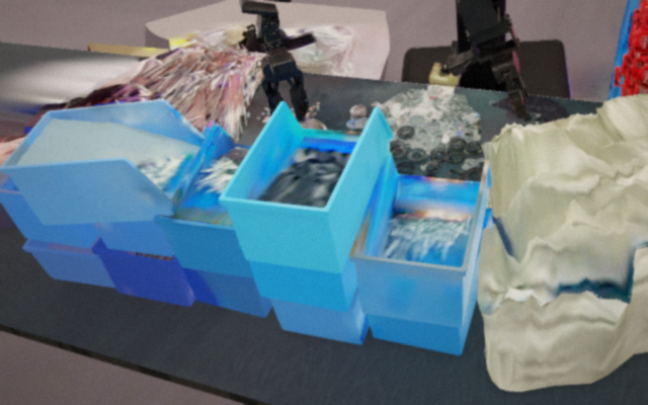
<question>Measure the filled blue parts bin seen at (313, 211) to pixel (345, 189), straight line.
A. 0.3 feet
B. 0.6 feet
C. 1.1 feet</question>
<answer>A</answer>
<question>Where along the depth axis is pixel (634, 43), counting from the camera?
A. 9.3 feet
B. 4.4 feet
C. 6.4 feet
D. 13.4 feet</question>
<answer>C</answer>
<question>From the camera's point of view, which is nearer: pixel (230, 122) or the filled blue parts bin seen at (313, 211)?
A. the filled blue parts bin seen at (313, 211)
B. pixel (230, 122)</question>
<answer>A</answer>
